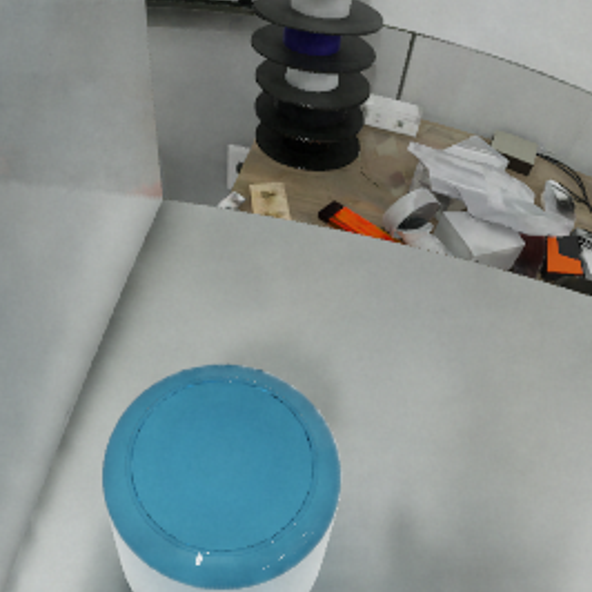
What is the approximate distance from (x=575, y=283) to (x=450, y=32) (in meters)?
0.540

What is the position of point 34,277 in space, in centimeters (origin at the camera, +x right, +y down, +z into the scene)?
(-8.4, -0.8, 15.6)

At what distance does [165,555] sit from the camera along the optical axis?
0.099 meters

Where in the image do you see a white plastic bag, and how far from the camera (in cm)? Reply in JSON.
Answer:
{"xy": [461, 176], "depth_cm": 83.2}

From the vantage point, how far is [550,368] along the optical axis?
0.248m

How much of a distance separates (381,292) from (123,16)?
175mm

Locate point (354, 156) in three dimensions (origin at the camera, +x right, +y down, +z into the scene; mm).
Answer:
(113, -262, 966)

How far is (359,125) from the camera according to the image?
2.981 feet

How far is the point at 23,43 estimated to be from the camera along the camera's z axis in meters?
0.121

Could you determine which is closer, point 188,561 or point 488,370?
point 188,561

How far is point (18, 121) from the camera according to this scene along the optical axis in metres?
0.129

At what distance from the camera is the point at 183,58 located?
1.098 meters

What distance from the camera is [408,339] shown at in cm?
24.7

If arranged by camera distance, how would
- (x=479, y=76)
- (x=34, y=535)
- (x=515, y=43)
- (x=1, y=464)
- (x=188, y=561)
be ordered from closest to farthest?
(x=188, y=561) < (x=1, y=464) < (x=34, y=535) < (x=515, y=43) < (x=479, y=76)

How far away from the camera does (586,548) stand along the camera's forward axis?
0.624 feet

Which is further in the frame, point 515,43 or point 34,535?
point 515,43

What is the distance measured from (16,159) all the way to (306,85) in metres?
0.779

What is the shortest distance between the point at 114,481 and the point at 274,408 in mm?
41
